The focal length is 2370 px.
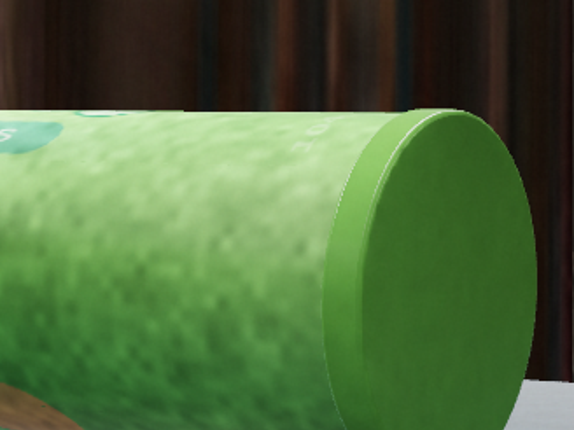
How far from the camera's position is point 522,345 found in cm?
44.3

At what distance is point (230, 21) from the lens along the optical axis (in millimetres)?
1052

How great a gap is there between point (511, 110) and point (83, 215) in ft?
2.290

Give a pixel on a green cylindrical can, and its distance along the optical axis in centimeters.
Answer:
(184,249), 41.3 centimeters

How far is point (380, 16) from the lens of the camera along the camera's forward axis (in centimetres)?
108.3

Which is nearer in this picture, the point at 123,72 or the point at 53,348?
the point at 53,348

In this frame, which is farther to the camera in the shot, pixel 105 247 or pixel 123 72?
pixel 123 72

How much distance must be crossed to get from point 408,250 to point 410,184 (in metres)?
0.011

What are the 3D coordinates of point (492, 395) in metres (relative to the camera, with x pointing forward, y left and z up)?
(0.433, -0.038, -0.033)

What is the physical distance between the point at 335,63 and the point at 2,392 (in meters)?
0.643

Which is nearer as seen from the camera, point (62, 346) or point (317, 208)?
point (317, 208)

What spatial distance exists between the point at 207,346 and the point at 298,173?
0.034 metres

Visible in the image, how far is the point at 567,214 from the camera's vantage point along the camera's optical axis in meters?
1.123

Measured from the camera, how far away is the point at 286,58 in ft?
3.488

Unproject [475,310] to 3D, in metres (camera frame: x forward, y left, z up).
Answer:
(0.426, -0.034, -0.017)

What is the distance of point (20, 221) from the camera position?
43.4 cm

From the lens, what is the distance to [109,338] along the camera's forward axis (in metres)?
0.422

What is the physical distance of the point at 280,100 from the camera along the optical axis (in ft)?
3.487
